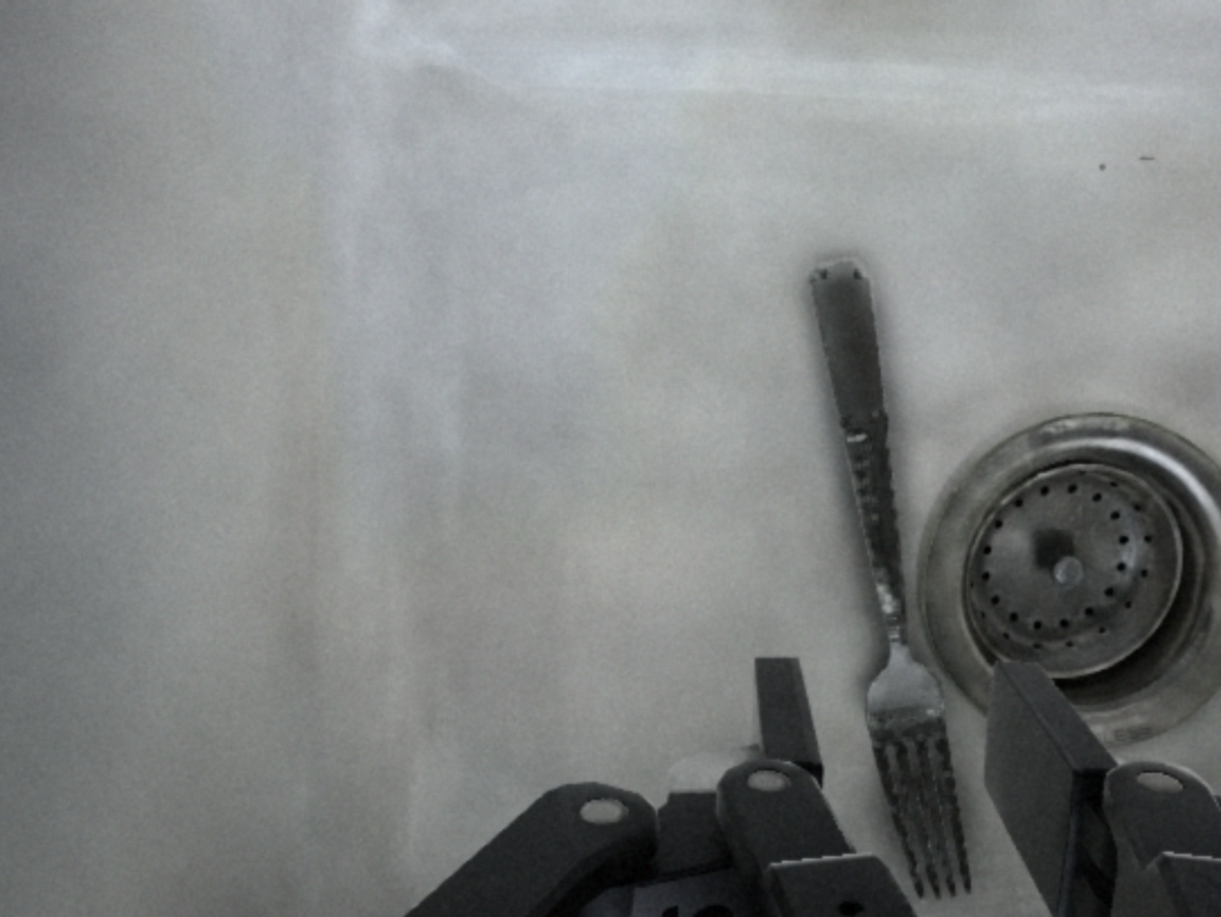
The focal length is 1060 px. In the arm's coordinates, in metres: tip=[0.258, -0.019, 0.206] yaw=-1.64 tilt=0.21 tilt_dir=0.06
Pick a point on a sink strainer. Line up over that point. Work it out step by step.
Sink strainer: pixel (1091, 577)
Spot straight below the gripper: (806, 592)
Offset right in the picture ~ 0.109 m
Offset up in the picture ~ 0.004 m
Picture right, in the arm's axes = (cos(yaw), sin(yaw)) = (cos(-1.64), sin(-1.64)) = (-0.069, -0.998)
Picture up, in the arm's axes = (-sin(yaw), cos(yaw)) = (0.998, -0.069)
Move = offset right * picture right + offset up * picture up = 0.109 * (-0.069, -0.998) + 0.004 * (0.998, -0.069) = (-0.004, -0.109) m
New position = tip + move = (0.258, -0.019) + (-0.004, -0.109) = (0.254, -0.128) m
Length of the move = sqrt((-0.004)**2 + (-0.109)**2) = 0.109 m
Lined up already (within 0.02 m)? 0.109 >= 0.02, so no
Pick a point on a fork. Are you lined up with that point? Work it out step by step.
Fork: pixel (854, 336)
Spot straight below the gripper: (806, 592)
Offset right in the picture ~ 0.013 m
Offset up in the picture ~ 0.083 m
Picture right, in the arm's axes = (cos(yaw), sin(yaw)) = (cos(-1.64), sin(-1.64)) = (-0.069, -0.998)
Picture up, in the arm's axes = (-sin(yaw), cos(yaw)) = (0.998, -0.069)
Move = offset right * picture right + offset up * picture up = 0.013 * (-0.069, -0.998) + 0.083 * (0.998, -0.069) = (0.082, -0.019) m
New position = tip + move = (0.258, -0.019) + (0.082, -0.019) = (0.340, -0.038) m
Length of the move = sqrt(0.082**2 + (-0.019)**2) = 0.084 m
Lined up (within 0.02 m)? 0.084 >= 0.02, so no
